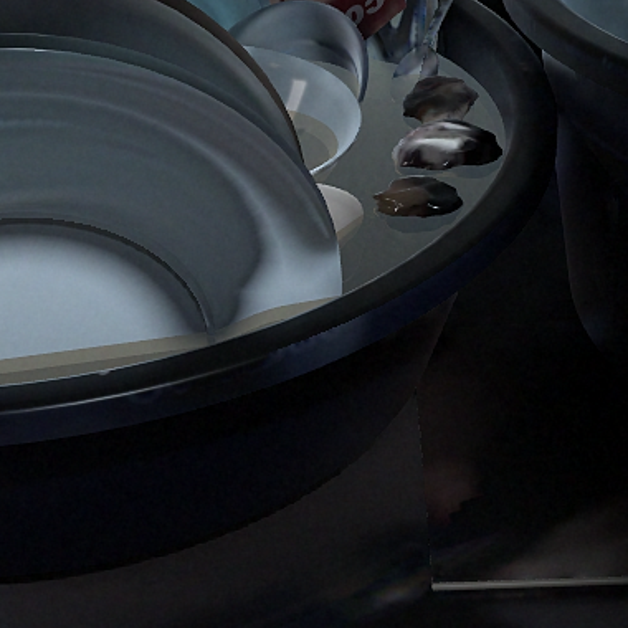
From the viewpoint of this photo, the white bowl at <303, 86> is 68.5 cm away.
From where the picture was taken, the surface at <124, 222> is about 45.6 cm away.
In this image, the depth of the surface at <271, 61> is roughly 69.4 cm.
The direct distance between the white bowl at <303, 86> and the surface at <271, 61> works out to 2.4 cm.
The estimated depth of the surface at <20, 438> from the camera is 45.3 cm.
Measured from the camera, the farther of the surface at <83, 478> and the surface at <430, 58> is the surface at <430, 58>.
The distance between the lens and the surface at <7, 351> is 48.6 cm.
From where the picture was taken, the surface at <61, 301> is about 47.5 cm away.
